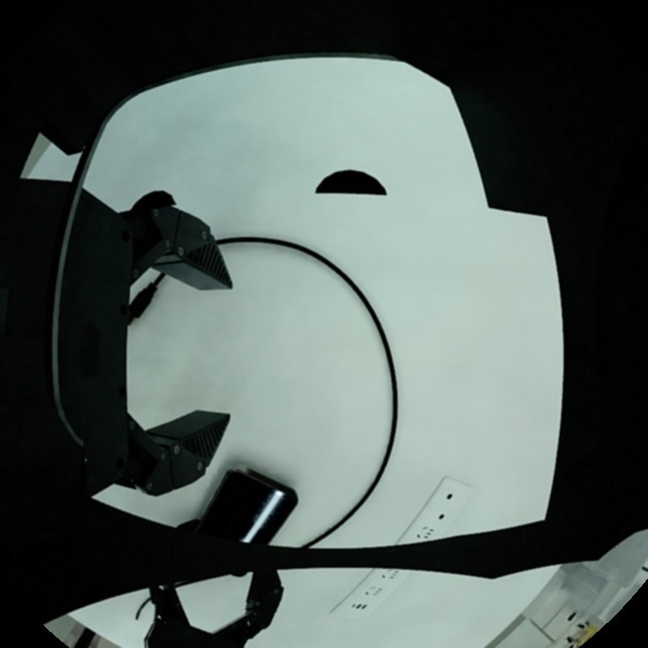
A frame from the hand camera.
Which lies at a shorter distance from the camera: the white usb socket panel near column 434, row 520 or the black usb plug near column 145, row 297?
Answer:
black usb plug
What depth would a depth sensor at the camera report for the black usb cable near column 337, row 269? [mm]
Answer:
283
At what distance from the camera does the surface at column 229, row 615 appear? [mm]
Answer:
246
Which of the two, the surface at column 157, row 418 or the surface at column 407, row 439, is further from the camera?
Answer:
surface at column 407, row 439
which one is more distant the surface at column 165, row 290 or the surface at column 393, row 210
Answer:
surface at column 393, row 210
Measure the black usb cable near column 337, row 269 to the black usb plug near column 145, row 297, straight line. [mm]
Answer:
200
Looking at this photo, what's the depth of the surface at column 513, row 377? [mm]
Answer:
321
